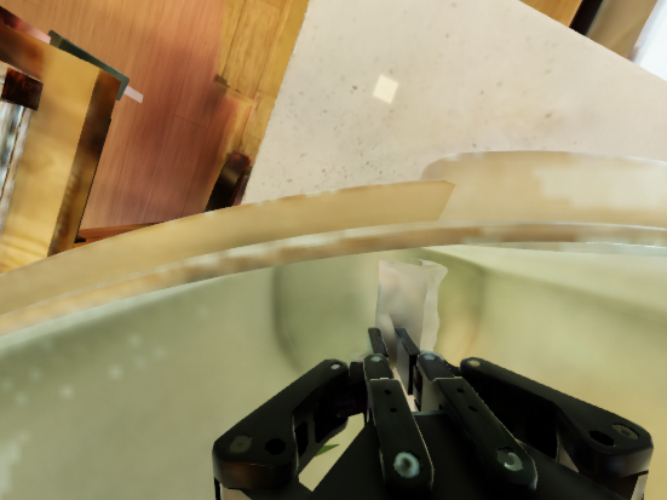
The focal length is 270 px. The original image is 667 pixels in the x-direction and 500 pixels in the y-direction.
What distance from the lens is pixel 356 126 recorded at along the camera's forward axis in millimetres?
233

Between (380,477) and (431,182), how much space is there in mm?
71

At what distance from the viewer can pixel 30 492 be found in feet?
0.254

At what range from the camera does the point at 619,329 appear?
129 millimetres

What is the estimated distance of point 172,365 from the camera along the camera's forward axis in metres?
0.133

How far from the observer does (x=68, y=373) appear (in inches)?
3.44

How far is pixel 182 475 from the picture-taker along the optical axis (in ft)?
0.410

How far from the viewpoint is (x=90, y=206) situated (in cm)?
118.5

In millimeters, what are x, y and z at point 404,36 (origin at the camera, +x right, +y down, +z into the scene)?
(60, -173, 223)

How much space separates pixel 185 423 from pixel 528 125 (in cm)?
32.7

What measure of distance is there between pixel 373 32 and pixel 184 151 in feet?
3.711

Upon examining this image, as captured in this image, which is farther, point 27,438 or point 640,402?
point 640,402

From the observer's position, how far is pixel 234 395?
175mm

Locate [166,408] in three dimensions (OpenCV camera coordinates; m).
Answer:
(-0.077, 0.075, 0.127)

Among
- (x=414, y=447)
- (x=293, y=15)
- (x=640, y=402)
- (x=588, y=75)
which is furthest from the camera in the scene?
(x=293, y=15)

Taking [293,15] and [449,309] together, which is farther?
[293,15]

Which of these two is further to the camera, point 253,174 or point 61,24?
point 61,24

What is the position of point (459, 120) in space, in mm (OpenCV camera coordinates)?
(110, -111, 229)

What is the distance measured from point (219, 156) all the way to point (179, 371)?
3.790 feet

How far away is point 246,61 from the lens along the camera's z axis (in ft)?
3.585

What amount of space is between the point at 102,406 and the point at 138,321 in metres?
0.030

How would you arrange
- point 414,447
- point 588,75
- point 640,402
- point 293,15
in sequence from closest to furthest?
point 414,447 < point 640,402 < point 588,75 < point 293,15

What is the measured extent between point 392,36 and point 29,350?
0.280 metres
